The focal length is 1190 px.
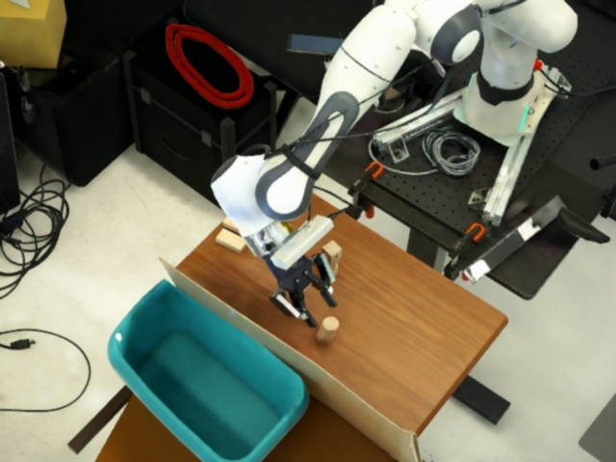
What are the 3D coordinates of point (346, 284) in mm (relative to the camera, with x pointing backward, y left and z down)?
(-2413, -77, 109)

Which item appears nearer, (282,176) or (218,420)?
(282,176)

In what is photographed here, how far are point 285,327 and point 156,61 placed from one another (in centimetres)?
113.7

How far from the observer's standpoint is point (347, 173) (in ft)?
8.60

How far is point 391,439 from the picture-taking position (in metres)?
2.20

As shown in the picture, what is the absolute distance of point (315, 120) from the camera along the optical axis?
2.06 metres

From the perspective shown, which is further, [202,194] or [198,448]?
[202,194]

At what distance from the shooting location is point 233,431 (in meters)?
2.36

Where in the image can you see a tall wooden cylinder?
[324,332]

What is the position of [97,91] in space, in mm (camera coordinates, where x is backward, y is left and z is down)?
(-3244, 575, -380)

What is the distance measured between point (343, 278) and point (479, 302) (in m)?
0.28

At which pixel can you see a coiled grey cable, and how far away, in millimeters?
[433, 157], 2616 millimeters

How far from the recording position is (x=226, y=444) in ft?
7.70

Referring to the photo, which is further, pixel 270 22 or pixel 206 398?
pixel 270 22

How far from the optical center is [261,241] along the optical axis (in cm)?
219.4

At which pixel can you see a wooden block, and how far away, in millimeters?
(231,239), 2450 millimeters

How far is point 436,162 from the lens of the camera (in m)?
2.61

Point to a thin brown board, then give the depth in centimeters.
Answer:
(404,443), 214.6 centimeters

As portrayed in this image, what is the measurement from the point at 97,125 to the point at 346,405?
142.2cm

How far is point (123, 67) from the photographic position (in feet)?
10.77

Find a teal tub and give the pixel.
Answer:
(221, 408)

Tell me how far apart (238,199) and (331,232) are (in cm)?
37.0
